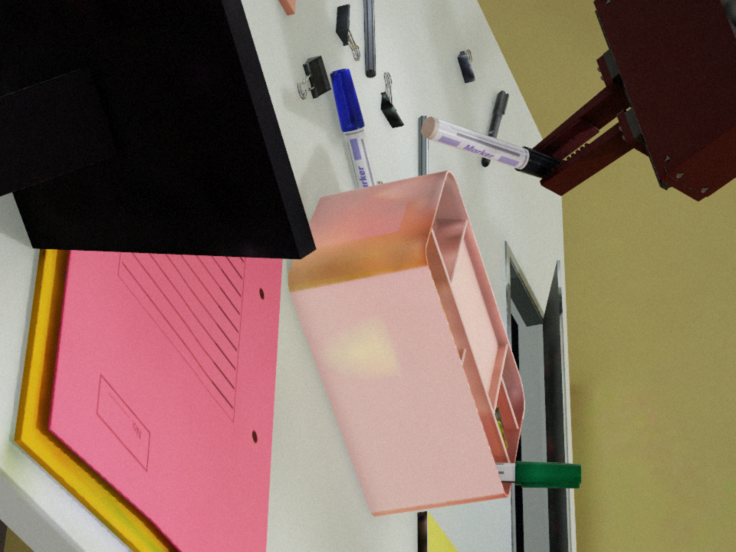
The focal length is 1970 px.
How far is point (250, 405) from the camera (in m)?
1.141
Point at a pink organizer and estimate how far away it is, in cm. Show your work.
Location: (438, 386)
Edges: (357, 188), (459, 504)
Size in the image = √((459 - 357)² + (504 - 188)²) = 332 px
Actual size ≈ 22.5 cm
Depth = focal length · actual size / size in the image = 1970 · 22.5 / 332 = 133.5 cm
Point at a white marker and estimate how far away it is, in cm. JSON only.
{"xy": [464, 143], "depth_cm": 130.0}
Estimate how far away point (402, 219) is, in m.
1.295
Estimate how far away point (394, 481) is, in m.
1.330
